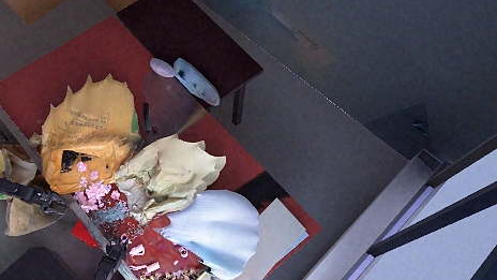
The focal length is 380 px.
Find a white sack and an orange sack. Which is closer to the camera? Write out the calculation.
White sack: pixel (214, 232), depth ≈ 163.2 cm
Orange sack: pixel (84, 131), depth ≈ 197.4 cm
Compare the depths: 163.2 < 197.4
Closer to the camera: white sack
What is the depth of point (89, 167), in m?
2.045
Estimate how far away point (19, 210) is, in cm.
238.5
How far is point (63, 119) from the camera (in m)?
1.989
